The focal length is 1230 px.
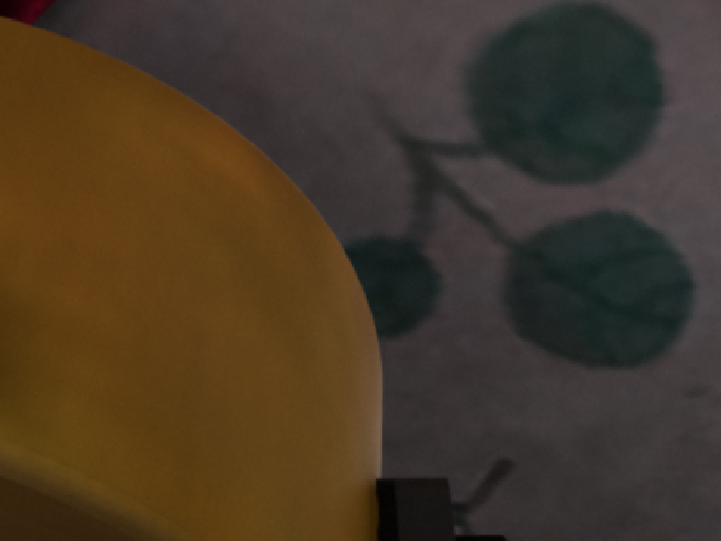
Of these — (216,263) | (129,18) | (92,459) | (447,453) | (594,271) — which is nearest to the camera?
(92,459)

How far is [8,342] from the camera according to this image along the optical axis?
0.079 meters

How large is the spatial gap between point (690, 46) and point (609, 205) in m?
0.030

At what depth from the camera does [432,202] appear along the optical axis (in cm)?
20.7

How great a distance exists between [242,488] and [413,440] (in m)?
0.154

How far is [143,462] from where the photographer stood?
8.0 cm

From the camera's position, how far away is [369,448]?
0.116 meters

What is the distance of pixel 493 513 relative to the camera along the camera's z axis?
0.251 m

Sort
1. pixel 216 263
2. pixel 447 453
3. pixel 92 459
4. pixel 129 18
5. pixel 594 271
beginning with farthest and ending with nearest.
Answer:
pixel 447 453 > pixel 594 271 > pixel 129 18 > pixel 216 263 > pixel 92 459

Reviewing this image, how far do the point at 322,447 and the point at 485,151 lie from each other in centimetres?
10.8

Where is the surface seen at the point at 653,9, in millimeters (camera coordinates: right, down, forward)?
(44, -39, 186)

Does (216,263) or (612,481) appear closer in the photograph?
(216,263)

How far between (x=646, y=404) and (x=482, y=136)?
0.067 metres

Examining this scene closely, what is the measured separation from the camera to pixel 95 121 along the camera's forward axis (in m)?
0.104

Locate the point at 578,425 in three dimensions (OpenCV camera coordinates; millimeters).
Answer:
(42, 30, 237)

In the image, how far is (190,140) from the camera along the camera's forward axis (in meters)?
0.111

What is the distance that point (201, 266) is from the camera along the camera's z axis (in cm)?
9.9

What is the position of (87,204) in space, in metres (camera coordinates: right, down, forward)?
(-0.021, -0.005, 0.095)

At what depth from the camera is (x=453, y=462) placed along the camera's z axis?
0.242 m

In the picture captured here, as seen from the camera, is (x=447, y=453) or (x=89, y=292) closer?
(x=89, y=292)

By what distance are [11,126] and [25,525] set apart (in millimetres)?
35
